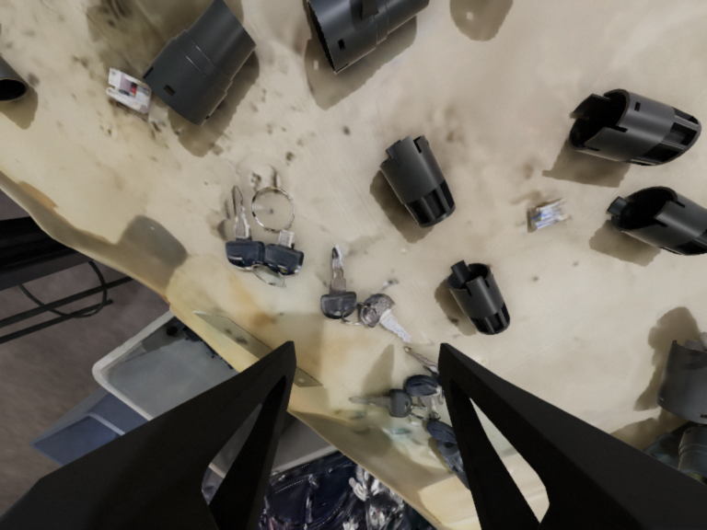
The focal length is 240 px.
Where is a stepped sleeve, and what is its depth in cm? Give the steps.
Pixel: (215, 38)
Opposite edges: (167, 104), (238, 20)
Size in pixels = √((238 − 167)² + (104 − 20)²) = 110 px
Real size ≈ 4.4 cm
Depth = focal length × real size / size in pixels = 240 × 4.4 / 110 = 9.6 cm
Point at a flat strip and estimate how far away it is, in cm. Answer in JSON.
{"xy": [242, 339], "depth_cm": 17.2}
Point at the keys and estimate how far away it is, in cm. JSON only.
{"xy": [291, 260], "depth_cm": 14.4}
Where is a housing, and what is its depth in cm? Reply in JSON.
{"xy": [608, 131], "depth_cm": 10.0}
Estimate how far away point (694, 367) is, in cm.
15.2
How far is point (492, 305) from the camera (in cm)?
13.2
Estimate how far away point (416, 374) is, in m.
0.174
